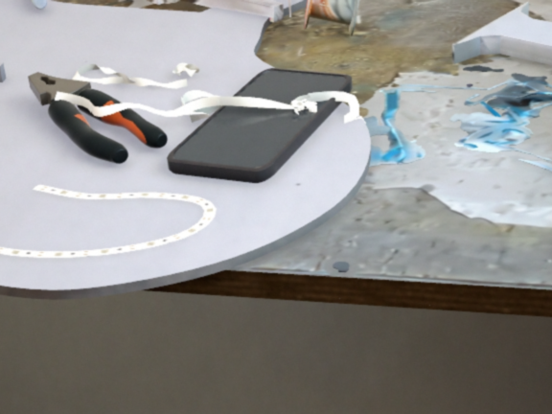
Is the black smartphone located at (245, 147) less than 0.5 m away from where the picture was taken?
No
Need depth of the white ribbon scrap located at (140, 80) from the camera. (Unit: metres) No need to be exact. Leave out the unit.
1.2
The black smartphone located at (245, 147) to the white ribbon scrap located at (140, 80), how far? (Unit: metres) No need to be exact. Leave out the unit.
0.2
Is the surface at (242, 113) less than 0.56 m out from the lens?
No
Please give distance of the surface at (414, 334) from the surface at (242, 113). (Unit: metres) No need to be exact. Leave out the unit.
1.0
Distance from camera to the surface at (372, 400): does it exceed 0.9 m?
Yes
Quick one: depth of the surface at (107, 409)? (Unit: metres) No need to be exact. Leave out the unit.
2.2
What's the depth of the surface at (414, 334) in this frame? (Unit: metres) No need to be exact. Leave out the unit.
2.0
